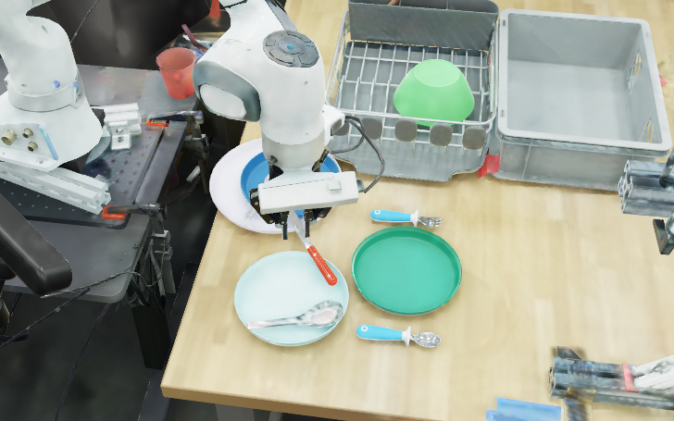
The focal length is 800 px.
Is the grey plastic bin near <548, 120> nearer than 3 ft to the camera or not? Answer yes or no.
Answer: No
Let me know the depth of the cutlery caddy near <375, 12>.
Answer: It's 5.4 ft away.
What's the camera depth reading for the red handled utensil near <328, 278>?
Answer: Depth: 4.3 ft.
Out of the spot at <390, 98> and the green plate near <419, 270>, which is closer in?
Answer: That's the green plate near <419, 270>.
